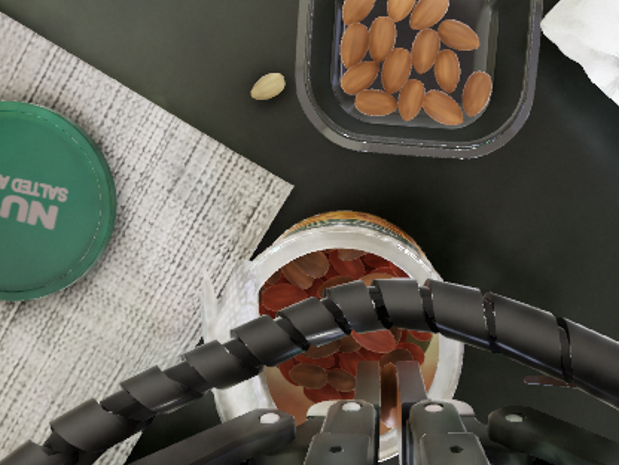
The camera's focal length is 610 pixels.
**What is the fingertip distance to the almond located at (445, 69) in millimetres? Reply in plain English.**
I'd put it at 136 mm.

